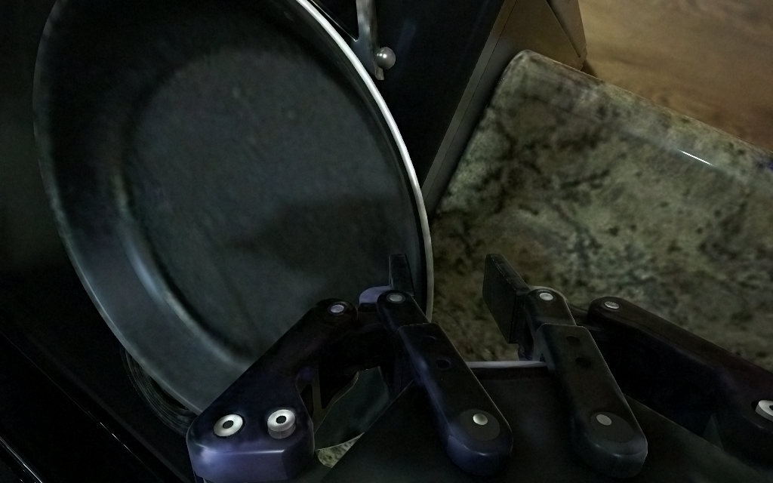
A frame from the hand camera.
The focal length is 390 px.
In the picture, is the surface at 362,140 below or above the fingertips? above
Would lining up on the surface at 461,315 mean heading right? yes
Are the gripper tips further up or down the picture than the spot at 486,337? up
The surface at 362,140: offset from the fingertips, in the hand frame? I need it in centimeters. left: 3.6 centimetres; up: 5.0 centimetres; forward: 4.5 centimetres
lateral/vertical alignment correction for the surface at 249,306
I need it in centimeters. left: 11.8 centimetres; down: 6.8 centimetres
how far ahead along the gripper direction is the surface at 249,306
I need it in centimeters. around 8.7 centimetres
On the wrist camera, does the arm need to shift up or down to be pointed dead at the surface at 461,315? down
